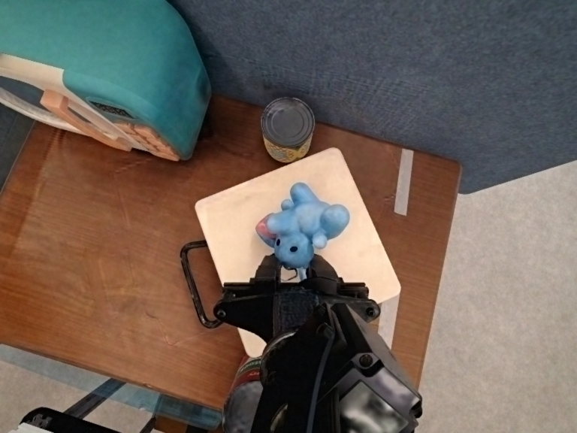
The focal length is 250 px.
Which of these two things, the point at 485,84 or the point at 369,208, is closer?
the point at 485,84

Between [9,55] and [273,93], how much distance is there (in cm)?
23.9

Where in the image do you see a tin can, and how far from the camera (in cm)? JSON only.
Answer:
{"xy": [280, 117], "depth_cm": 29.8}

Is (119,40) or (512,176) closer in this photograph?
(119,40)

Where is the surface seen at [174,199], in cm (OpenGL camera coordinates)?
(-15.3, 2.3, -33.5)

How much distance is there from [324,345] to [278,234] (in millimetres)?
125

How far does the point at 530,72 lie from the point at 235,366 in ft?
1.340

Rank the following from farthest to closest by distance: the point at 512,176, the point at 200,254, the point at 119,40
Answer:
the point at 512,176
the point at 200,254
the point at 119,40

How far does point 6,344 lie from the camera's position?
31.0 centimetres

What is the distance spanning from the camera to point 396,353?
1.018 ft

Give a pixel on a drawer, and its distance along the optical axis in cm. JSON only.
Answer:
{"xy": [183, 258], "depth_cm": 28.5}

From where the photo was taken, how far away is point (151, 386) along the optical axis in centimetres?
30.2

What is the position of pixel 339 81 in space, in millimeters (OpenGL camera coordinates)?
(55, 145, -268)

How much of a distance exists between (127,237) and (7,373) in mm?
1138

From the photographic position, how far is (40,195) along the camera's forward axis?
1.094 ft

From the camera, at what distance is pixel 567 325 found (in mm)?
952

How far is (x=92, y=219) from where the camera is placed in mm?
330

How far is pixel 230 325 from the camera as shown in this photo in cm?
31.3

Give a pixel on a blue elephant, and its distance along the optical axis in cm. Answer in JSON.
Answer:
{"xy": [294, 234], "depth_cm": 19.0}

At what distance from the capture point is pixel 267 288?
0.162m
